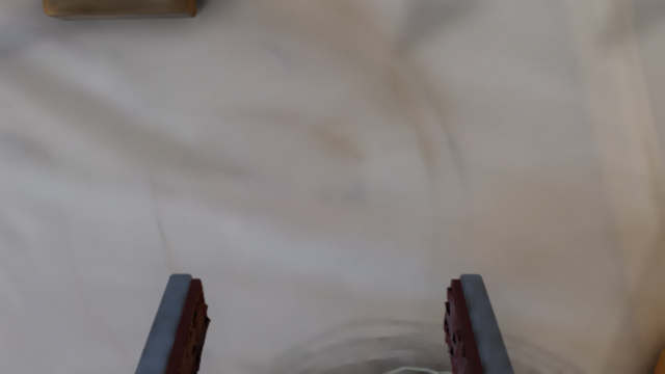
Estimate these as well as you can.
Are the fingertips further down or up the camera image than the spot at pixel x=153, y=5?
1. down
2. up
1
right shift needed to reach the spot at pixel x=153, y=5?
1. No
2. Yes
1
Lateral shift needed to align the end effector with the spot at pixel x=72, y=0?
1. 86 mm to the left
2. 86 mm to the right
1
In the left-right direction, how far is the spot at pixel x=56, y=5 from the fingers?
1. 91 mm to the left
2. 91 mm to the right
1
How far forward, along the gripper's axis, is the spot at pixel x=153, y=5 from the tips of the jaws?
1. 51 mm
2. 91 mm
2
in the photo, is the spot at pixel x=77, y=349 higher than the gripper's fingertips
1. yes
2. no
2
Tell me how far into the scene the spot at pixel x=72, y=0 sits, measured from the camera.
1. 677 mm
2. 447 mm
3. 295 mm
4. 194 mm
4
